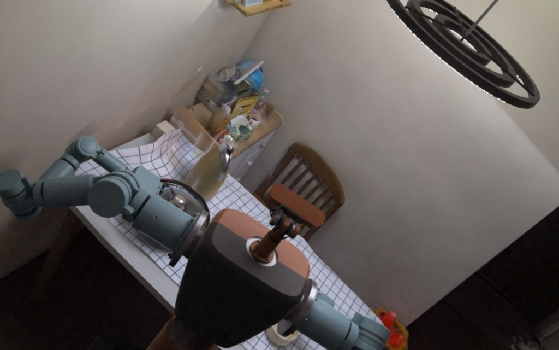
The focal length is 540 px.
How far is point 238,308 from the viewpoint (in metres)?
1.341

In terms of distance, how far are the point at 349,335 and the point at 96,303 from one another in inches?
58.12

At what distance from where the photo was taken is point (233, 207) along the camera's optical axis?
7.489 ft

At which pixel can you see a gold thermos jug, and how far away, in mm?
(203, 183), 2138 mm

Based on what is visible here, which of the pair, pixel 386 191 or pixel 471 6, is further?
pixel 386 191

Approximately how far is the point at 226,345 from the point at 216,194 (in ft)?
3.042

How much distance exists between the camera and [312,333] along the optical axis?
1.395 m

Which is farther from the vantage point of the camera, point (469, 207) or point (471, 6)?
point (469, 207)

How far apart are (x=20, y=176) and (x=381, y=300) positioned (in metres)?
2.208

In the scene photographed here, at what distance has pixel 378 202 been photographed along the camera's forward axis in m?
2.842

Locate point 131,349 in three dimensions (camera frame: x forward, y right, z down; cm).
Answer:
(210.0, -58.0, 68.0)

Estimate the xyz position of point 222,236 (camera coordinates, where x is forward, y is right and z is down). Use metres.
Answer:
(1.317, -0.139, 0.151)

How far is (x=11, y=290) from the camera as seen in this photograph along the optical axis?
2293 millimetres

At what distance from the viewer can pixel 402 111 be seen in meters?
2.607

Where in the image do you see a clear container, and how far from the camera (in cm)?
[204,139], 228.6 cm

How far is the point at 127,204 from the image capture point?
132.3 cm

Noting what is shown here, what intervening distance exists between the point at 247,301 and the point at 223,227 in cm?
19.0

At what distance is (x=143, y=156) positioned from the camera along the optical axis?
7.106 ft

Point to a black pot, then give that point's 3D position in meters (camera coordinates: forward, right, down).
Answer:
[170, 180], at (2.005, -0.407, 0.019)

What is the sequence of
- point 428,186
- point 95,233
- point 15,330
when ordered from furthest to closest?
point 428,186, point 15,330, point 95,233

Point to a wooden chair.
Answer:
(320, 169)
